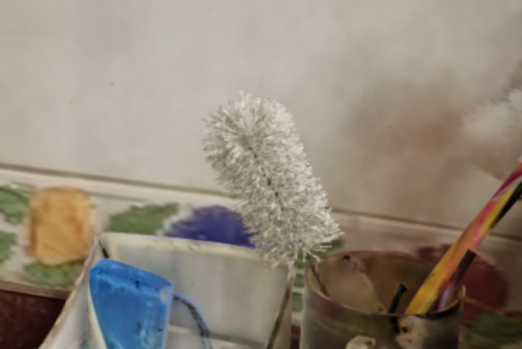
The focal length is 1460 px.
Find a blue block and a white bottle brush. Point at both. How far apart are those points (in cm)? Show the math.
Blue block: pixel (132, 322), depth ~ 90.3 cm
White bottle brush: pixel (295, 218), depth ~ 83.1 cm
Offset across the image ~ 11.4 cm
Depth offset = 90.3 - 83.1 = 7.2 cm
Straight-line distance = sqrt(offset across the image**2 + depth offset**2) = sqrt(11.4**2 + 7.2**2) = 13.5 cm
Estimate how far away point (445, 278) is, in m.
0.835
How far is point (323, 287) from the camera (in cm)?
84.5
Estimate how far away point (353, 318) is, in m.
0.797
